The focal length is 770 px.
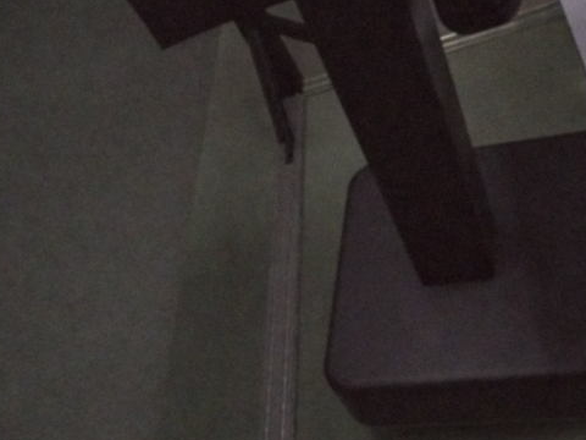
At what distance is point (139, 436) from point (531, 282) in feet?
3.334

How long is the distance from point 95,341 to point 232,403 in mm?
519

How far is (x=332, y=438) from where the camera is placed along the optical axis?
1.645 meters

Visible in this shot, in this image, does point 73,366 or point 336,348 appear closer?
point 336,348

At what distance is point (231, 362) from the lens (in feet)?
6.203

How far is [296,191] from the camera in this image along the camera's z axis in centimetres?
216.5

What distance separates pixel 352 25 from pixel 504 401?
72.6cm

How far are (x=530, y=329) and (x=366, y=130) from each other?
0.476 m

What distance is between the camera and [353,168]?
85.11 inches

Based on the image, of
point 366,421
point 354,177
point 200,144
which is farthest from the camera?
point 200,144

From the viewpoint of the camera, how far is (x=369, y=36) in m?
1.021

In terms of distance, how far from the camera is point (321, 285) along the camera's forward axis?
193.1cm

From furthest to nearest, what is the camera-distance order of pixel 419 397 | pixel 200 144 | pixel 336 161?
pixel 200 144, pixel 336 161, pixel 419 397

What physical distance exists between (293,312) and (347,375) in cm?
49.2

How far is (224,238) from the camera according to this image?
218.6 centimetres

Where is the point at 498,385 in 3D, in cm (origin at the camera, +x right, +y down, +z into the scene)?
(35.3, 28.4, 129.8)

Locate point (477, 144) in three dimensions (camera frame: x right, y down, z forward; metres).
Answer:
(0.497, -0.202, 2.025)

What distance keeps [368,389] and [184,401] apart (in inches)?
25.13

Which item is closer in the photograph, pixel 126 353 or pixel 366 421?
pixel 366 421

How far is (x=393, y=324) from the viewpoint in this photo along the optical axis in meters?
1.438

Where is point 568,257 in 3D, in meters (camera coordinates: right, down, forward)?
(0.508, 0.069, 1.382)

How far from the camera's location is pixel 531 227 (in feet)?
4.769

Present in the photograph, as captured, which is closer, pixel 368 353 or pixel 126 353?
pixel 368 353
